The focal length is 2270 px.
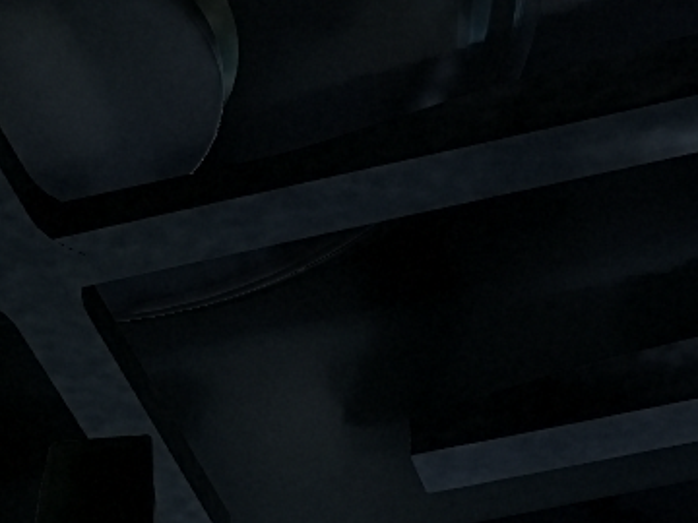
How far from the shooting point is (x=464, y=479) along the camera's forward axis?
0.343 m

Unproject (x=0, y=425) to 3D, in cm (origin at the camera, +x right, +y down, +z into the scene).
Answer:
(-6.2, 2.9, 40.5)

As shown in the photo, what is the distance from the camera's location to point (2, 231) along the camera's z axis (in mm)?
298

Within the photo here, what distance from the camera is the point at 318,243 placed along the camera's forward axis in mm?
362

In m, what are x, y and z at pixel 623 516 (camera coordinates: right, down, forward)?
(0.046, 0.043, 0.381)

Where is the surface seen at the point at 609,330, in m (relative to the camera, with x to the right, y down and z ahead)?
(0.044, 0.012, 0.384)

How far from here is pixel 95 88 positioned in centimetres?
31.7

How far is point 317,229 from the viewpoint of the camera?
30.0cm

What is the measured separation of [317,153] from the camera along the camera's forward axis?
296 mm

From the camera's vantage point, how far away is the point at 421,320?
1.282ft

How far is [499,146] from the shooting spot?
0.949ft

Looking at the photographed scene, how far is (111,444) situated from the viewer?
0.506 ft
